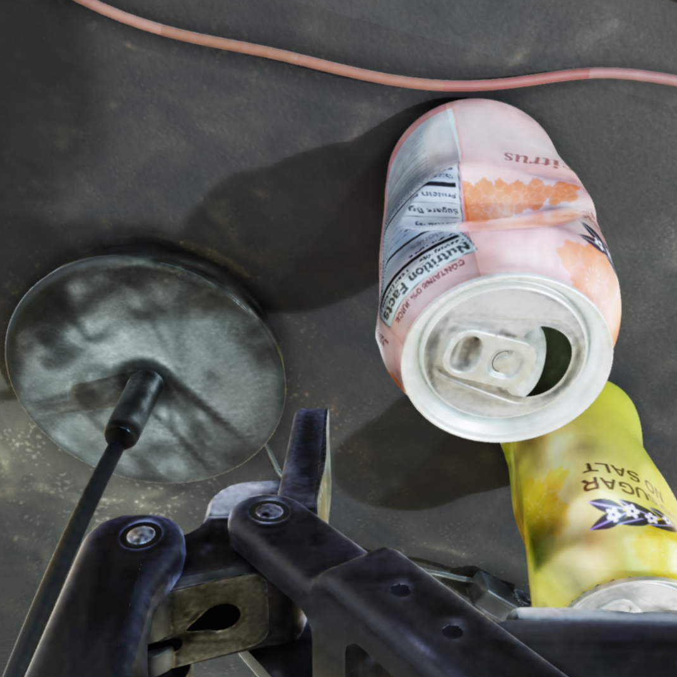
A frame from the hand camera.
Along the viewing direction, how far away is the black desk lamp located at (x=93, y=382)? 32.3 cm
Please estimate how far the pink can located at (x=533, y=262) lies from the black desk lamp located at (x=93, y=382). 21.5 cm
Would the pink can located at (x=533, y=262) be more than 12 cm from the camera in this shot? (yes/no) yes
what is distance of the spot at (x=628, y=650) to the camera 8.7 cm
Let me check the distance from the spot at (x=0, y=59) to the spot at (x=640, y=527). 28.0 cm
